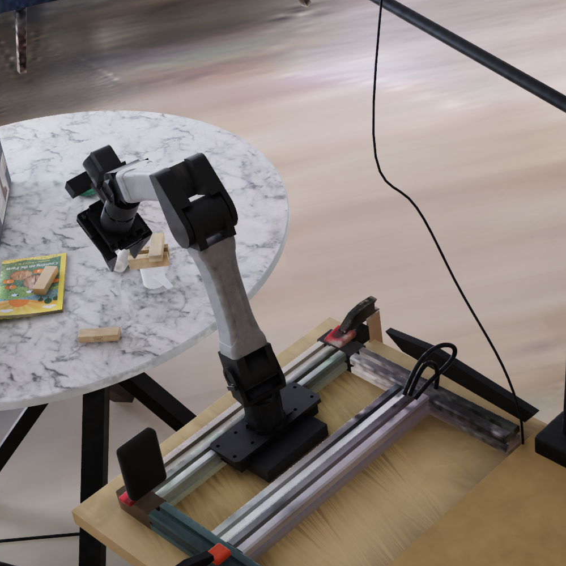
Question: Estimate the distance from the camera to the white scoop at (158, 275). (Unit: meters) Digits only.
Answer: 2.61

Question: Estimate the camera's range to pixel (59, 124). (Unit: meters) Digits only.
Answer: 3.22

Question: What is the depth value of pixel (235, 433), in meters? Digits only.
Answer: 2.25

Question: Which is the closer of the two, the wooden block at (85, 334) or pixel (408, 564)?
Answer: pixel (408, 564)

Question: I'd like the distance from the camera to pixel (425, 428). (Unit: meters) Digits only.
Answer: 2.27

